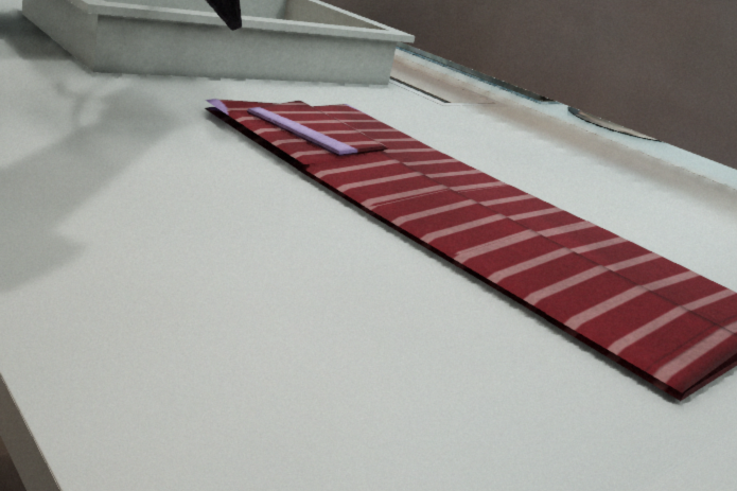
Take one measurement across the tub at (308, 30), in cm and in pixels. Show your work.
True size ~ 41.3 cm
Opposite edges: (22, 8), (393, 57)
Apparent size = sqrt((393 - 22)**2 + (57 - 8)**2) = 374 px
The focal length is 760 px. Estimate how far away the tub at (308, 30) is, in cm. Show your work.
Distance = focal length * true size / apparent size = 760 * 41.3 / 374 = 83.9 cm
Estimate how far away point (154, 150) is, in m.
0.530
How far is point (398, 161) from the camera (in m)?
0.576
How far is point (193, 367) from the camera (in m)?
0.301
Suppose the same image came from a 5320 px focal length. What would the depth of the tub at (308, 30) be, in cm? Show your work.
Distance = focal length * true size / apparent size = 5320 * 41.3 / 374 = 587.5 cm
